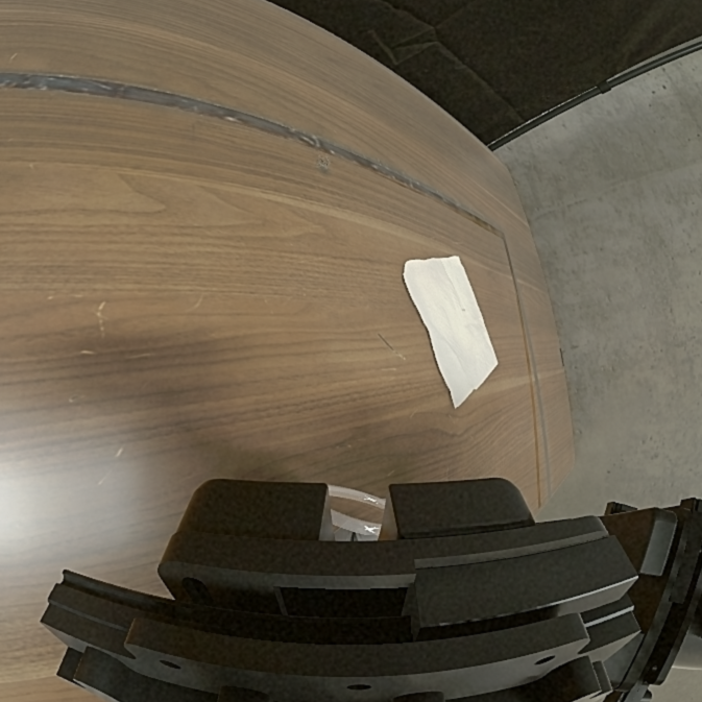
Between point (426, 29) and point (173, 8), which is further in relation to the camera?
point (426, 29)

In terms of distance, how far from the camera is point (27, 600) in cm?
9.6

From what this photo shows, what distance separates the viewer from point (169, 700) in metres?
0.027

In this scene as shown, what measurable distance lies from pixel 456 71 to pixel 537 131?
0.340 m

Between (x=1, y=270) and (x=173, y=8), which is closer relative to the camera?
(x=1, y=270)

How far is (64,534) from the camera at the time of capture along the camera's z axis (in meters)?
0.121

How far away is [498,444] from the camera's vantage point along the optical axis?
1.375 ft

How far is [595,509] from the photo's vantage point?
0.644 m

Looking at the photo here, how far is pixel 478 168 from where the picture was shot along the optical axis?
0.606 meters

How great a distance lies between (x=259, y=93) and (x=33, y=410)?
1.000ft

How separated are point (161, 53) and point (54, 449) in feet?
0.991

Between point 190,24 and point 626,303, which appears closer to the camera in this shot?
point 190,24

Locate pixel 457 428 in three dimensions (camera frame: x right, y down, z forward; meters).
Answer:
(0.110, 0.079, 0.360)

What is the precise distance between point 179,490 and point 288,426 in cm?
8.1

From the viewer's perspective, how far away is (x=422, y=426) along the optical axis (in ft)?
1.051

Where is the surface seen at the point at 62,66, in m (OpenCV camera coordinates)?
(-0.203, -0.206, 0.144)

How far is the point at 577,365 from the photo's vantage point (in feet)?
2.281

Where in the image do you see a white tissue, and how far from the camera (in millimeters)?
(463, 347), 397 millimeters
